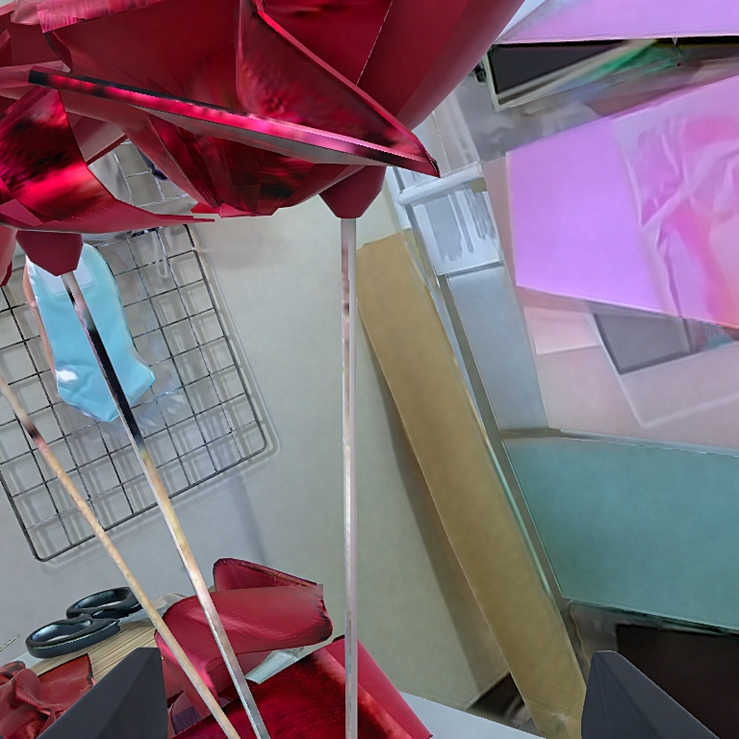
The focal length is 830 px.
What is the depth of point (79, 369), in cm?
100.1
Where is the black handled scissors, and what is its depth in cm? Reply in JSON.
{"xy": [105, 622], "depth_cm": 49.2}
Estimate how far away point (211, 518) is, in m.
1.160
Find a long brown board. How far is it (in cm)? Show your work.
Location: (391, 303)
Edges: (435, 507), (505, 479)
Span in pixels = sqrt((505 - 435)^2 + (507 - 479)^2) = 75 px
True span: about 11.8 cm
Depth = focal length * true span / span in pixels = 830 * 11.8 / 75 = 130.6 cm
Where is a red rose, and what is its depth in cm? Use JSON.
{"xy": [159, 68], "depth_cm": 9.8}
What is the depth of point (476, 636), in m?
1.421
